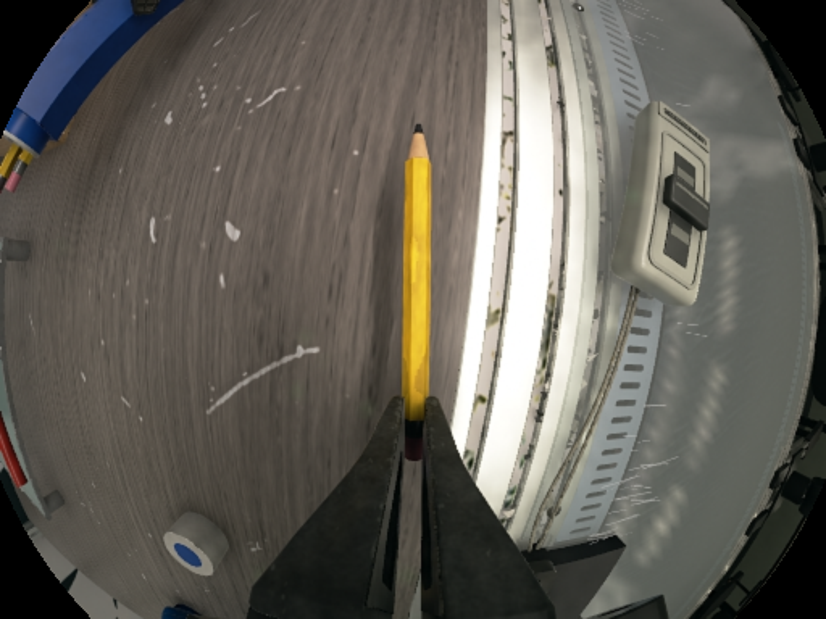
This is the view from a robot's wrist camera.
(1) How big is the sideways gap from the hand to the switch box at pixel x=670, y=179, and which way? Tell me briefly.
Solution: Maybe 12.3 centimeters right.
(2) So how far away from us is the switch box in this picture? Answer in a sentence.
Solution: The camera is 10.3 centimeters from the switch box.
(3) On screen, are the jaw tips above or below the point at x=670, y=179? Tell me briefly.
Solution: In the camera image, the jaw tips are below the point at x=670, y=179.
